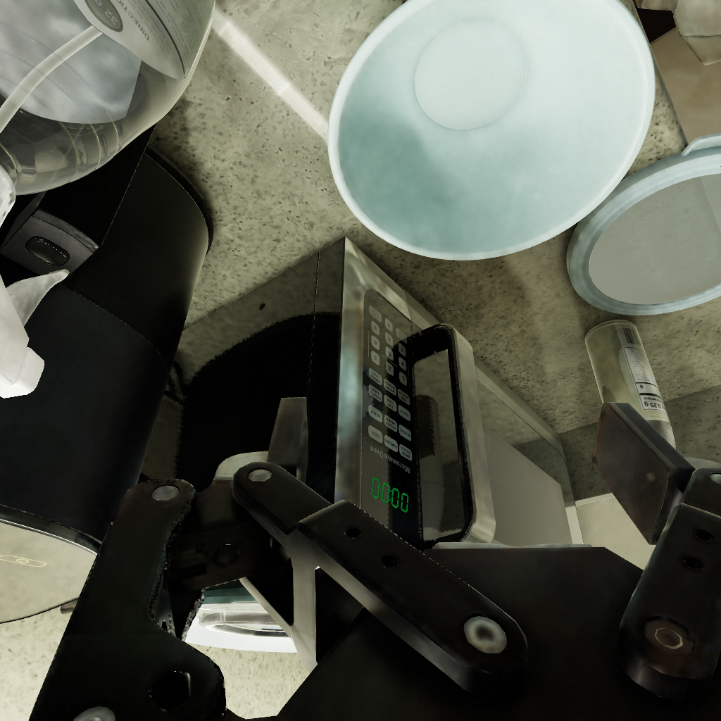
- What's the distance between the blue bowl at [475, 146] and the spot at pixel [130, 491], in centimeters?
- 36.8 cm.
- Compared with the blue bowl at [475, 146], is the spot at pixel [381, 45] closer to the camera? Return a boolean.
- True
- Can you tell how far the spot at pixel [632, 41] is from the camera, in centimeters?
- 27.5 cm.
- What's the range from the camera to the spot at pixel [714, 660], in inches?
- 2.9 in.
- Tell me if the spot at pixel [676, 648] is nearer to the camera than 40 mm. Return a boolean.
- False
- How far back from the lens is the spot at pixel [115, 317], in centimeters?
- 33.8 cm.
